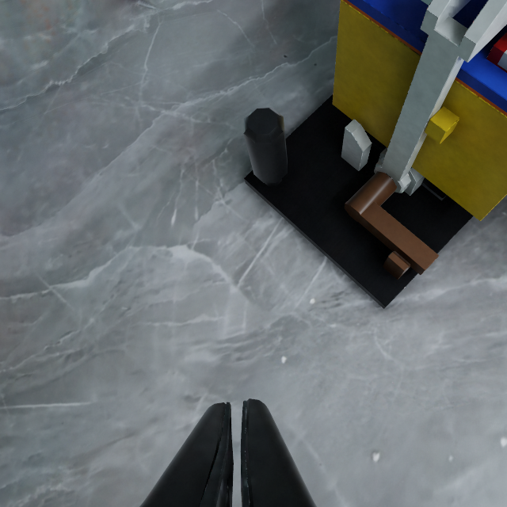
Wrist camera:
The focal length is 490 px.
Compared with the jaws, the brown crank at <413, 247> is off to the right.
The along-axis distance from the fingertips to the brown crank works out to 0.182m.
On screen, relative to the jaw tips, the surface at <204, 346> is higher.
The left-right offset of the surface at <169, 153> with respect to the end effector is 0.056m to the left.
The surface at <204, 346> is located 0.214m from the end effector's fingertips.
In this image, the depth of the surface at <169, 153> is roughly 0.343m.
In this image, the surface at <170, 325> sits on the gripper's left.
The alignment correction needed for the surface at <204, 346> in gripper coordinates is 0.027m to the left and 0.110m down.
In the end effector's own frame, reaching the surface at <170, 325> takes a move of 0.049m to the left, 0.102m down and 0.192m forward.
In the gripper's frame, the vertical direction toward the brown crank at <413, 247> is down.
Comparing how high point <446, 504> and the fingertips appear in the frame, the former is lower.
